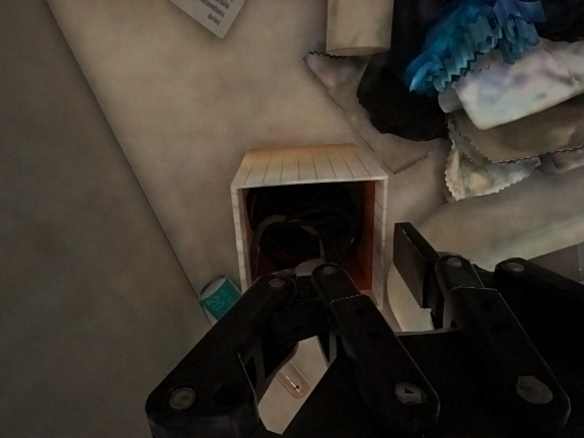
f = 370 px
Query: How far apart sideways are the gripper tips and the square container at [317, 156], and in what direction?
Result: From here, 20 millimetres to the left.
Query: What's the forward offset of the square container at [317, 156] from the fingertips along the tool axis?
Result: Around 31 millimetres forward.
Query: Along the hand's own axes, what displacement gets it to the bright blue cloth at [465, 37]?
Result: Go 37 millimetres to the right, 87 millimetres up and 8 millimetres forward.
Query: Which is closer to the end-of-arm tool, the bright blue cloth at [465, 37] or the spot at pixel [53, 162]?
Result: Closer one's the bright blue cloth at [465, 37].
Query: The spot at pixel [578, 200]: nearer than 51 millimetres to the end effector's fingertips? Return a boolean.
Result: False
